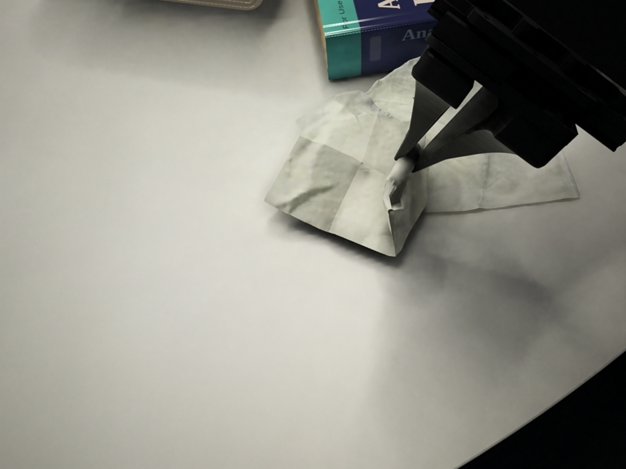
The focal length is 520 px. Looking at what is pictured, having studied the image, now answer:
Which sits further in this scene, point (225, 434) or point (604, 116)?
point (225, 434)

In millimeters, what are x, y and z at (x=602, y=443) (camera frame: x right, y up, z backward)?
(510, -368, -924)

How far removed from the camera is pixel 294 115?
1.280 feet

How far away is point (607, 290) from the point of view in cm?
31.1

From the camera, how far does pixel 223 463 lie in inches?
11.12

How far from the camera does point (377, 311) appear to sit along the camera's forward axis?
1.035 feet

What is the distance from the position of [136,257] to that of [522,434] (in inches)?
33.25

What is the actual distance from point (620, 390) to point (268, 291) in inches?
35.58

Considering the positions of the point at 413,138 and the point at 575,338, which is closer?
the point at 413,138

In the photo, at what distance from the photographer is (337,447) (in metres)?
0.282

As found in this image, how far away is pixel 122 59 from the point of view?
1.411 ft

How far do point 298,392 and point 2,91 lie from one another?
342 millimetres

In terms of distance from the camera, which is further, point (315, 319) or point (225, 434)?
point (315, 319)

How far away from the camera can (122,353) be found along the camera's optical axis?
31.5cm

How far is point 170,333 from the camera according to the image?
31.8 centimetres

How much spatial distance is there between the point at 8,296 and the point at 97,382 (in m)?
0.089

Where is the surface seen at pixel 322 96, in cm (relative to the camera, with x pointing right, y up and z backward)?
(0.7, 10.4, -39.7)

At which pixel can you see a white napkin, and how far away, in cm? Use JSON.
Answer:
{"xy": [381, 202], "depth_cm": 33.1}
